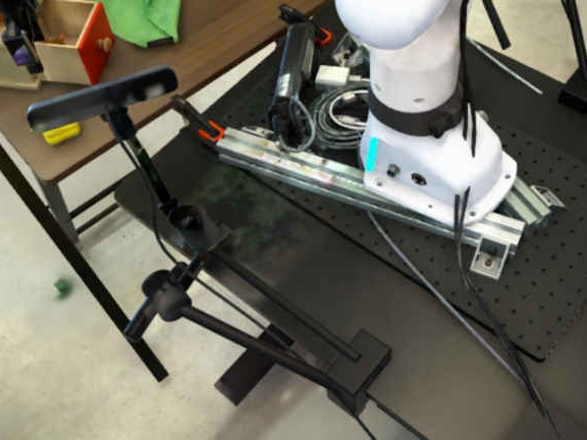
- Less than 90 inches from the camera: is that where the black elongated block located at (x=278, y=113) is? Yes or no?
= Yes
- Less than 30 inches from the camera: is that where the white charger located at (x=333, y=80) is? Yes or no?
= No
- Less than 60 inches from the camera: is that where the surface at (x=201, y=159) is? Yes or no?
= Yes
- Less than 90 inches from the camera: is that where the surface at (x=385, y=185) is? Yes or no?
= Yes
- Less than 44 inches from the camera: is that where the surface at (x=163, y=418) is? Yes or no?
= No
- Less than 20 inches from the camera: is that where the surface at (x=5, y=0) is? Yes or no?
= No
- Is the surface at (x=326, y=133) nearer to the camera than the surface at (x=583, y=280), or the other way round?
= surface at (x=583, y=280)
